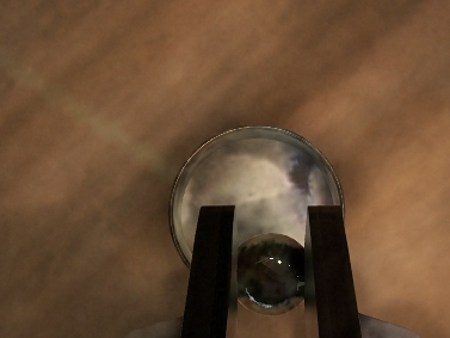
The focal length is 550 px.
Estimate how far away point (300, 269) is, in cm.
11.5
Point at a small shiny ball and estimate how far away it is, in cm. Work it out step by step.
Position in the image: (269, 253)
Edge pixels: (270, 232), (270, 316)
Size in pixels = 316 − 232 = 84 px
Real size ≈ 1.8 cm
Depth = focal length × real size ÷ size in pixels = 550 × 1.8 ÷ 84 = 11.8 cm
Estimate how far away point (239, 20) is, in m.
0.159
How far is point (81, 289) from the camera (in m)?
0.150
